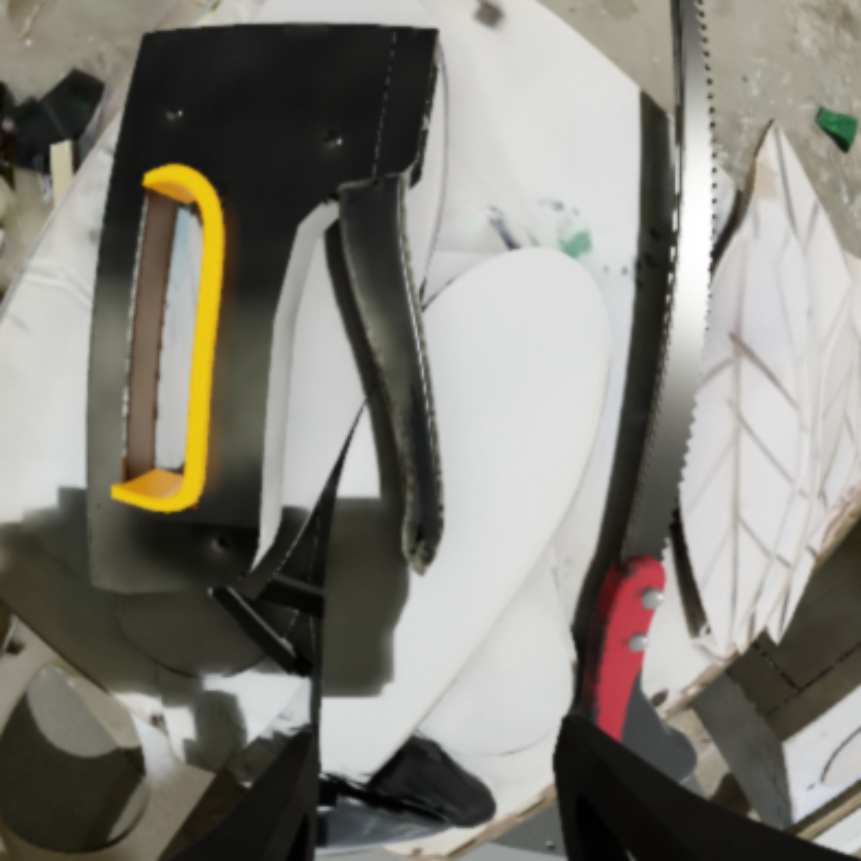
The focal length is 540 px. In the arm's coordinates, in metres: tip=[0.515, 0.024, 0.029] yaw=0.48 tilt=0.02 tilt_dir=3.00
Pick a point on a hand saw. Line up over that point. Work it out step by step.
Hand saw: pixel (610, 667)
Going straight down, the gripper lands at: (424, 557)
Error right in the picture ≈ 0.065 m
Error up in the picture ≈ -0.045 m
Picture right, in the arm's axes = (cos(yaw), sin(yaw)) = (cos(0.48), sin(0.48)) = (0.887, 0.462)
Picture up, in the arm's axes = (-sin(yaw), cos(yaw)) = (-0.462, 0.887)
Move = error right × picture right + error up × picture up = 0.065 × (0.887, 0.462) + (-0.045) × (-0.462, 0.887) = (0.078, -0.010) m
New position = tip + move = (0.515, 0.024) + (0.078, -0.010) = (0.593, 0.014) m
Length of the move = √(0.078² + (-0.010)²) = 0.079 m
Lined up before the move (within 0.02 m)? 0.079 ≥ 0.02, so no
